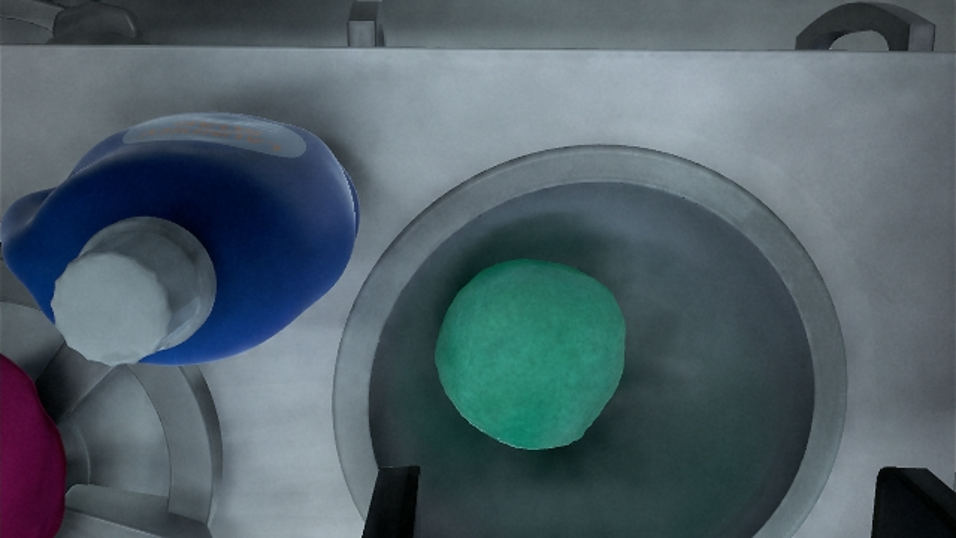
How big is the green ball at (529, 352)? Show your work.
True size ≈ 6.4 cm
Edge pixels: (488, 436), (572, 267)
Apparent size = √((572 − 488)² + (436 − 267)²) = 189 px
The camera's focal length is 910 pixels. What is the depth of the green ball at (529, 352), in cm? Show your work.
Depth = focal length × true size ÷ apparent size = 910 × 6.4 ÷ 189 = 30.8 cm
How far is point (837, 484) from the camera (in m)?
0.30
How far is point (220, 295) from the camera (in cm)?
17.3
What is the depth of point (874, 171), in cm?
28.2
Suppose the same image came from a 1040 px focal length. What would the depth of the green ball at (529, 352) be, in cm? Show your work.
Depth = focal length × true size ÷ apparent size = 1040 × 6.4 ÷ 189 = 35.2 cm
